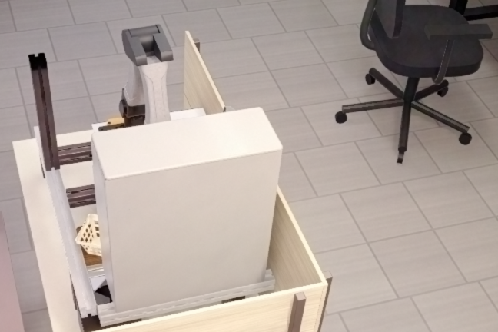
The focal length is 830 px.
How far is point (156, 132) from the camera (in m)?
1.73
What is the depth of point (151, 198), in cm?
171.3
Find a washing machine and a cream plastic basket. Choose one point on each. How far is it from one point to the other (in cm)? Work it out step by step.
Washing machine: pixel (180, 200), depth ≈ 174.6 cm
Cream plastic basket: pixel (97, 251), depth ≈ 212.8 cm
Difference across the image ≈ 26.9 cm
Depth difference = 212.8 − 174.6 = 38.2 cm
Distance = √(difference across the image² + depth difference²) = √(26.9² + 38.2²) = 46.7 cm
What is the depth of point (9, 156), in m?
3.62
